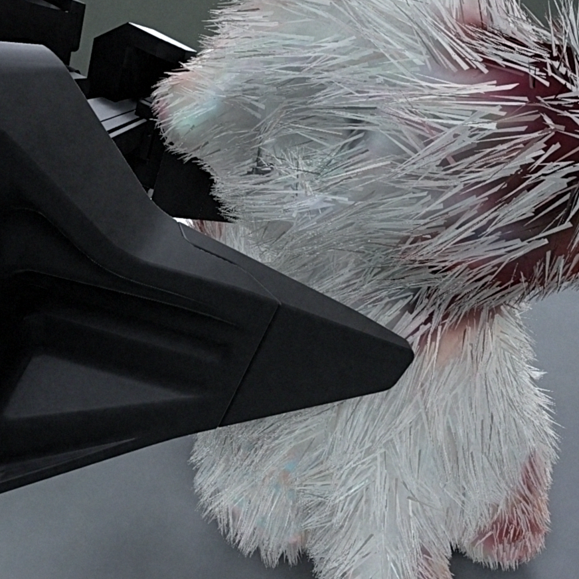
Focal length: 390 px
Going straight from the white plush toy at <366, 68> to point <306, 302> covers 4.4 cm.
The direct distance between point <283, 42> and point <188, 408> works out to 6.8 cm.
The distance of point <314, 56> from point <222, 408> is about 6.7 cm.
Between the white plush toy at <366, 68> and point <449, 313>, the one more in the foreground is the white plush toy at <366, 68>.
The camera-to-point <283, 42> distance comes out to 7.2 cm.
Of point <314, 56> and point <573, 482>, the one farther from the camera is point <573, 482>.
